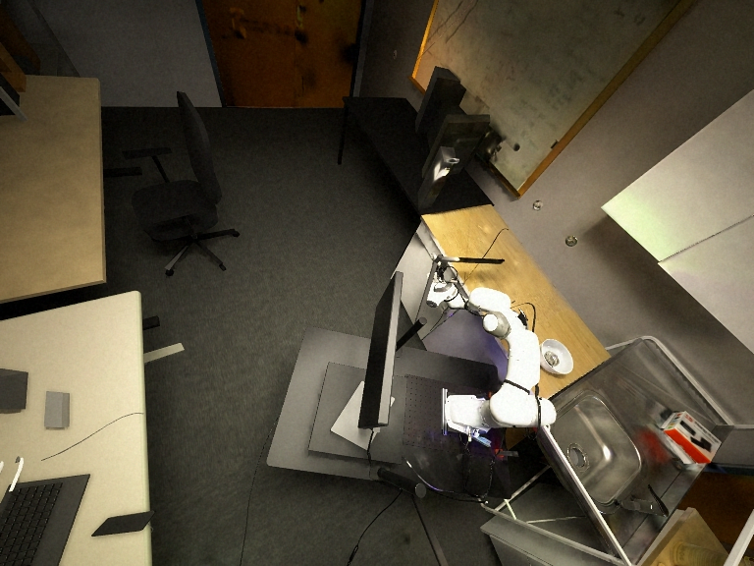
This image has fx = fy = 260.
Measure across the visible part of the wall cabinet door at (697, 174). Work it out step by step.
Physical size ~ 38.0 cm
Edge pixels: (677, 148), (735, 223)
Size in pixels = sqrt((735 - 677)**2 + (223 - 148)**2) = 95 px
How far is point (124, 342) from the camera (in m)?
1.128
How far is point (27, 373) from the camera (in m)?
1.001
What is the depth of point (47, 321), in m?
1.100
